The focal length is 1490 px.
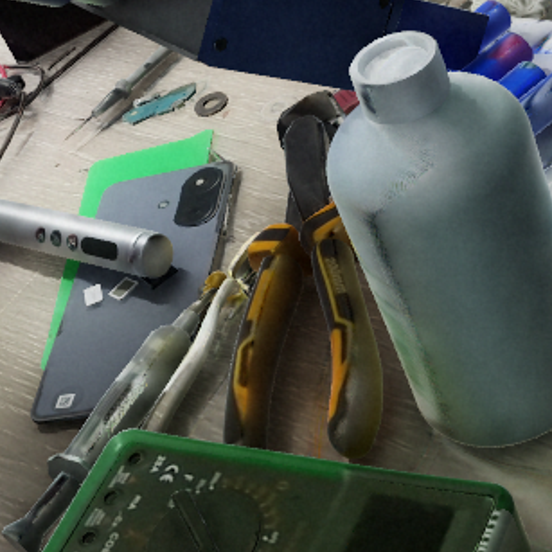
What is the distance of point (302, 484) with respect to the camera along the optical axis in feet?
1.74

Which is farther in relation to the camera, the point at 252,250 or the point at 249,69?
the point at 252,250

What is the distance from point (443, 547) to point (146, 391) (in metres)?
0.18

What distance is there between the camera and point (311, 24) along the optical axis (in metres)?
0.54

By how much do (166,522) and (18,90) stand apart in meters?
0.38

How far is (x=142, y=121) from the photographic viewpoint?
2.642 feet

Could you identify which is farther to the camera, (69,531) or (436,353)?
(69,531)

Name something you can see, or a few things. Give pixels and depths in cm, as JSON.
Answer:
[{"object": "white bottle", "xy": [455, 205], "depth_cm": 47.6}, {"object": "black probe cable", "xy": [2, 92], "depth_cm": 85.9}, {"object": "silver electric screwdriver", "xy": [62, 229], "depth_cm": 71.3}]

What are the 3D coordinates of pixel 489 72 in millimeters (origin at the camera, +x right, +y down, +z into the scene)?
(94, -89, 652)

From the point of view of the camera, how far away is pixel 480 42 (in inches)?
26.30

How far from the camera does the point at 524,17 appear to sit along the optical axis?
2.314 feet

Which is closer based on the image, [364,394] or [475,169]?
[475,169]

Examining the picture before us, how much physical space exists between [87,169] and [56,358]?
0.15 metres

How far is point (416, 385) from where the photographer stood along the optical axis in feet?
1.81

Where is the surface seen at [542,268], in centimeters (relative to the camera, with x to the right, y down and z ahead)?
(9.1, -0.2, 50.7)

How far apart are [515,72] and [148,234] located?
0.18 m

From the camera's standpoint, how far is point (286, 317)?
629 mm

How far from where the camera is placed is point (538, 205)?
498 millimetres
